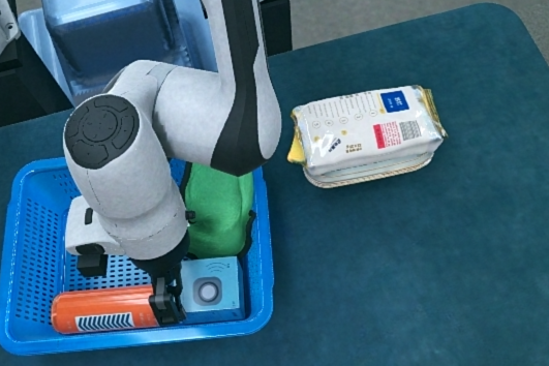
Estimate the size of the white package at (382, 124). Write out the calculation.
True size ~ 21.1 cm
Opposite edges: (292, 142), (437, 114)
Size in the image = sqrt((437 - 292)**2 + (142 - 114)**2) = 148 px
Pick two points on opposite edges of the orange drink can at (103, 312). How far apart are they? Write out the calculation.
True size ~ 5.7 cm
Opposite edges: (102, 288), (105, 330)
Size in the image = sqrt((105 - 102)**2 + (330 - 288)**2) = 42 px
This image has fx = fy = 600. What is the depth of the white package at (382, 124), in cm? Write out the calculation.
Distance from the camera = focal length * true size / size in the image = 600 * 21.1 / 148 = 85.5 cm
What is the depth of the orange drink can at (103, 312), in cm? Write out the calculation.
Distance from the camera = focal length * true size / size in the image = 600 * 5.7 / 42 = 81.4 cm
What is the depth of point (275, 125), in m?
0.599
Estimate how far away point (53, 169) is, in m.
0.854
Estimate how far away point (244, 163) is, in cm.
59.0
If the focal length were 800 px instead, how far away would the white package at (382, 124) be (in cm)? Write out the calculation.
Distance from the camera = focal length * true size / size in the image = 800 * 21.1 / 148 = 114.1 cm
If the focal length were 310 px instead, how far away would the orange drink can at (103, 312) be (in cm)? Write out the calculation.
Distance from the camera = focal length * true size / size in the image = 310 * 5.7 / 42 = 42.1 cm
